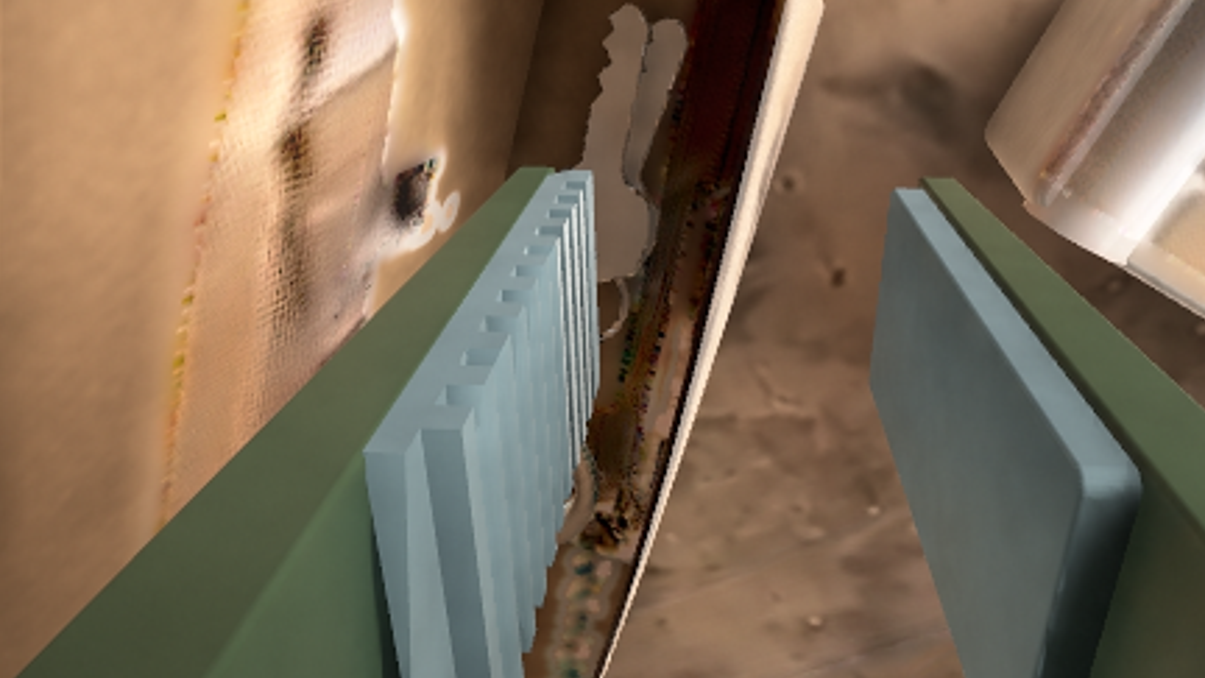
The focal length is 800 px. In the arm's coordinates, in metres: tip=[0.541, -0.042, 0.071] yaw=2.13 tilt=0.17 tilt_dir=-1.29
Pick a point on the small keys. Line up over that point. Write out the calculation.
Small keys: pixel (640, 113)
Spot straight below the gripper: (789, 142)
Error right in the picture ≈ -0.028 m
Error up in the picture ≈ 0.004 m
Picture right, in the arm's axes = (cos(yaw), sin(yaw)) = (cos(2.13), sin(2.13)) = (-0.531, 0.848)
Picture up, in the arm's axes = (-sin(yaw), cos(yaw)) = (-0.848, -0.531)
Move = error right × picture right + error up × picture up = -0.028 × (-0.531, 0.848) + 0.004 × (-0.848, -0.531) = (0.011, -0.026) m
Goal = tip + move = (0.541, -0.042) + (0.011, -0.026) = (0.552, -0.068) m
Length of the move = √(0.011² + (-0.026)²) = 0.028 m
Already lined up (within 0.02 m)? 0.028 ≥ 0.02, so no
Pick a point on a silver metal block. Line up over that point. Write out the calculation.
Silver metal block: pixel (1195, 107)
Spot straight below the gripper: (789, 142)
Error right in the picture ≈ 0.051 m
Error up in the picture ≈ 0.018 m
Picture right, in the arm's axes = (cos(yaw), sin(yaw)) = (cos(2.13), sin(2.13)) = (-0.531, 0.848)
Picture up, in the arm's axes = (-sin(yaw), cos(yaw)) = (-0.848, -0.531)
Move = error right × picture right + error up × picture up = 0.051 × (-0.531, 0.848) + 0.018 × (-0.848, -0.531) = (-0.042, 0.034) m
Goal = tip + move = (0.541, -0.042) + (-0.042, 0.034) = (0.499, -0.008) m
Length of the move = √((-0.042)² + 0.034²) = 0.054 m
Already lined up (within 0.02 m)? 0.054 ≥ 0.02, so no
